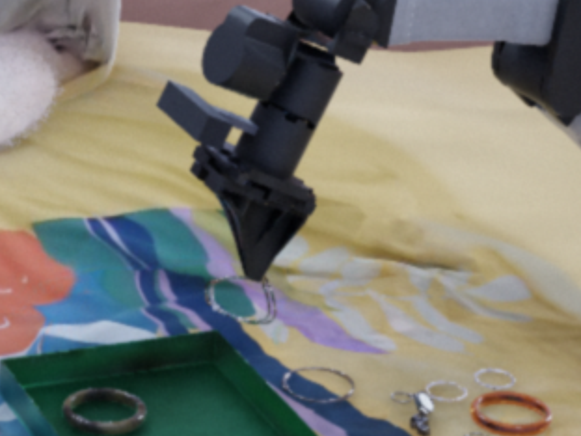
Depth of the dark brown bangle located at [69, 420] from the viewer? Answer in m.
2.32 metres.
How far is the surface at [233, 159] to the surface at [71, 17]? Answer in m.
0.48 metres.
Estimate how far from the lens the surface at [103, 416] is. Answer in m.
2.35 metres.
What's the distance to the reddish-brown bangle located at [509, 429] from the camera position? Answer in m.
2.37 metres.
